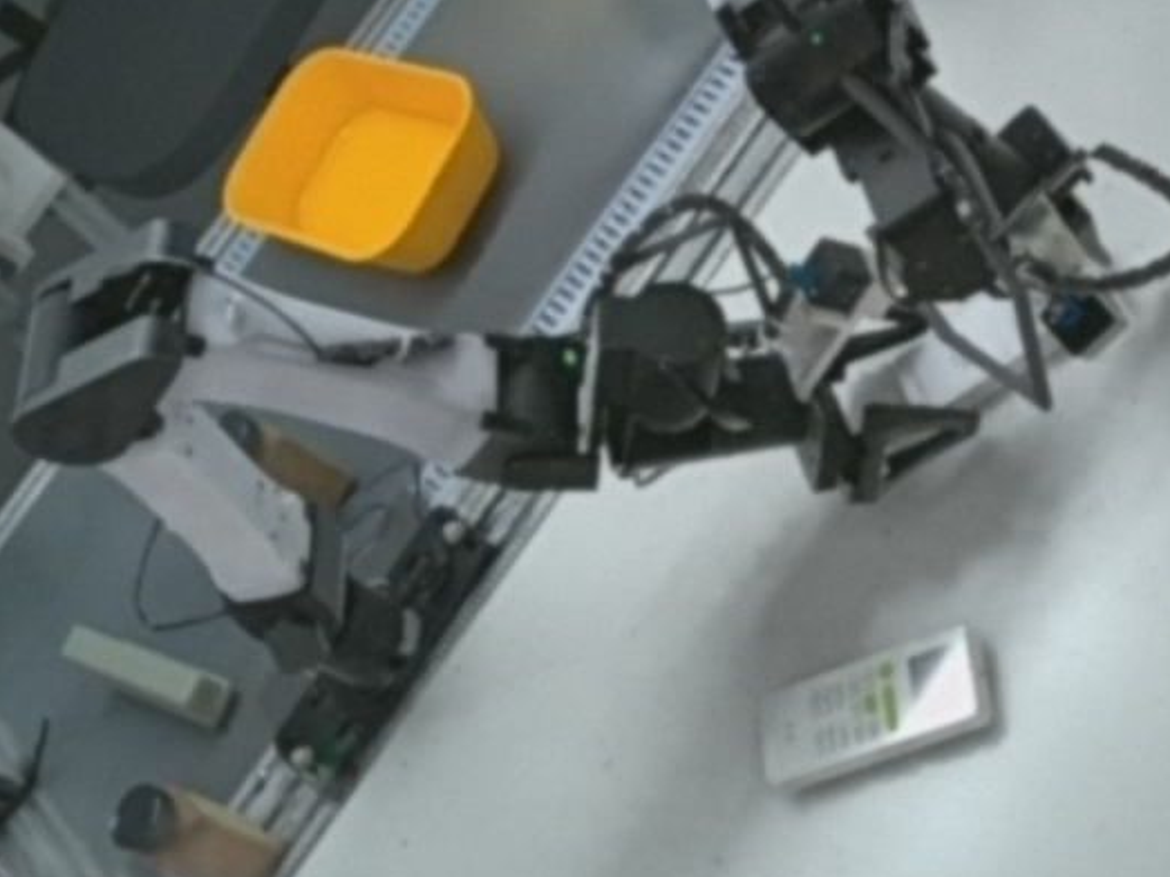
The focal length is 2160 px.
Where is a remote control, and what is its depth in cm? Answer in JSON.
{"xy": [869, 717], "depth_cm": 119.4}
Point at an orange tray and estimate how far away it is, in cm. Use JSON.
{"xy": [379, 180], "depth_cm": 174.3}
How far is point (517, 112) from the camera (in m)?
1.694
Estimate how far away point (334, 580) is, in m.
1.368
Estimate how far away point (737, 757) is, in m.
1.255
